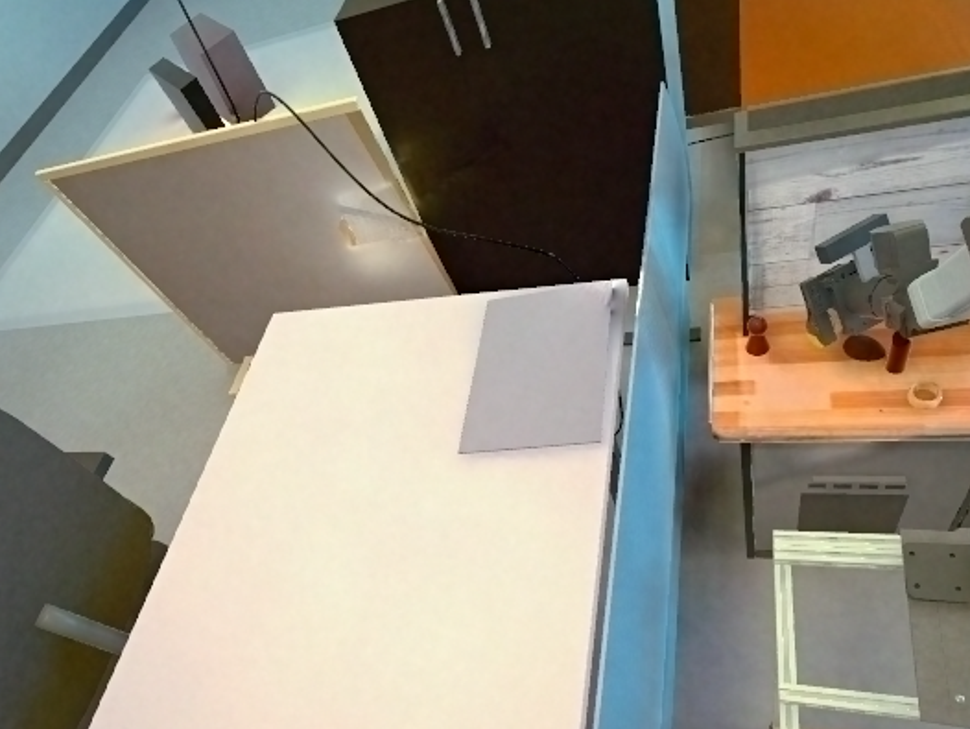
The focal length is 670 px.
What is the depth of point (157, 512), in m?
2.164
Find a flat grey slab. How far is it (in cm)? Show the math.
Pixel: (511, 395)
Opposite edges: (475, 363), (606, 372)
Apparent size = √((606 - 475)² + (372 - 363)²) = 131 px
True size ≈ 21.2 cm
Distance from the camera = focal length × true size / apparent size = 670 × 21.2 / 131 = 108.4 cm
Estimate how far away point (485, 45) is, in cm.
146.0
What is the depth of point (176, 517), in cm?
212.3
